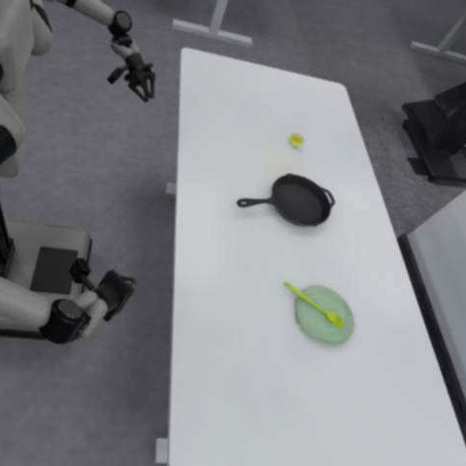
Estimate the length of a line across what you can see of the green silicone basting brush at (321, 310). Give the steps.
Actual size ≈ 18.4 cm
Opposite edges: (289, 289), (342, 324)
Apparent size = √((342 − 289)² + (324 − 289)²) = 64 px
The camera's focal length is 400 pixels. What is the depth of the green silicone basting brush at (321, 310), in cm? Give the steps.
Distance = focal length × actual size ÷ apparent size = 400 × 18.4 ÷ 64 = 115.0 cm
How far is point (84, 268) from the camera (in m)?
0.868
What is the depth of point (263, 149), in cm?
151.1
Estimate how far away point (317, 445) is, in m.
0.969
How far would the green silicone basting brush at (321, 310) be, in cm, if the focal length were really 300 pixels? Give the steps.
Distance = focal length × actual size ÷ apparent size = 300 × 18.4 ÷ 64 = 86.2 cm
